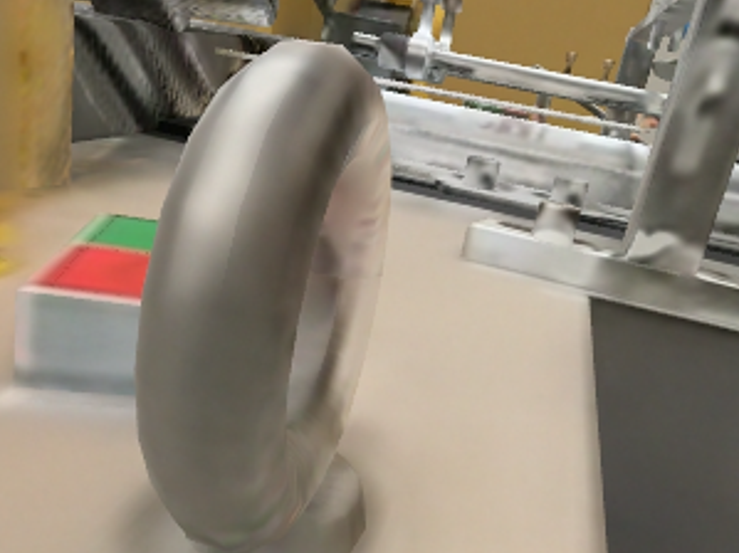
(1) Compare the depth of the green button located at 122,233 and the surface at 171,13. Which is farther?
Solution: The surface at 171,13 is more distant.
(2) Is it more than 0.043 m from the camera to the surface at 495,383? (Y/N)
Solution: Y
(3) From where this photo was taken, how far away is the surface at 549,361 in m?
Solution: 0.119 m.
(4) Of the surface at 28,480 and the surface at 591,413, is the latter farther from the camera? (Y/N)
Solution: Y
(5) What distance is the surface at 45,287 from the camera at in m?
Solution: About 0.084 m from the camera.
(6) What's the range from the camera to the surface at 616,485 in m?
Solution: 0.170 m.
